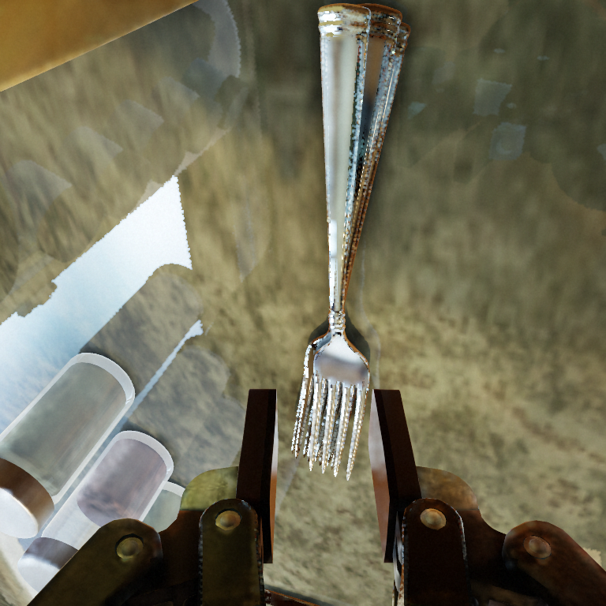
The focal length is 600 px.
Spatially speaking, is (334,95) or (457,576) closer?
(457,576)

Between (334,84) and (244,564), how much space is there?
0.468ft

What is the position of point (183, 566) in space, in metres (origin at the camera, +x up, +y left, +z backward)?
(-0.050, 0.023, -0.115)

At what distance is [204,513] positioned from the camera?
0.387 ft

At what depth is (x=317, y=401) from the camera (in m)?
0.271

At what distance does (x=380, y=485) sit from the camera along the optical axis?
0.141 metres

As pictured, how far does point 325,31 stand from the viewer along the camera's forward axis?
0.597 feet

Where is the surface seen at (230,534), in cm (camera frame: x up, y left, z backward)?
(-4.4, 1.4, -11.3)

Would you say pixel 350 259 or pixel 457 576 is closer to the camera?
pixel 457 576

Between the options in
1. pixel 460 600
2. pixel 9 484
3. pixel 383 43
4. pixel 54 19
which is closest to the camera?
pixel 460 600

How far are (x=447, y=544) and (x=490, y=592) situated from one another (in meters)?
0.013

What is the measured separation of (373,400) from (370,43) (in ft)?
0.353

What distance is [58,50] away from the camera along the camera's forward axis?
0.125 meters

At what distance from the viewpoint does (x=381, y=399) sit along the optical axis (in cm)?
15.1

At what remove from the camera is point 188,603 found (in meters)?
0.118

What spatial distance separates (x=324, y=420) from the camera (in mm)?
282

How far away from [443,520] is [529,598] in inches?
0.78
